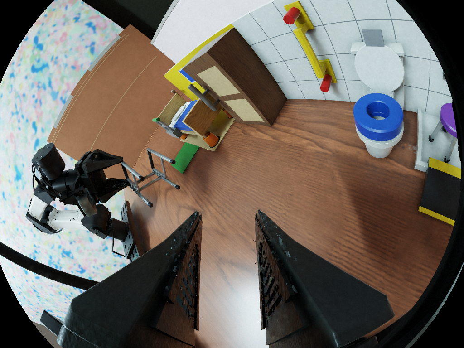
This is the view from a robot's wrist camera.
Question: what sideways move puts the gripper in line with the grab rail @ 304,22?
Answer: Looks like 9.5 cm to the right.

Question: Does reaching the red cylinder @ 292,16 mean moving the hand left or right?
Answer: From what I can see, right.

Question: Should the end effector go left or right so it's aligned with the thick blue ring?
Answer: Right, that's it.

Question: How far into the scene is the spot at 398,156, counting from the camera?
Answer: I'd estimate 14.1 cm.

Question: Am I to the right of the spot at 101,175, meaning I should slide left? True or false?
Answer: true

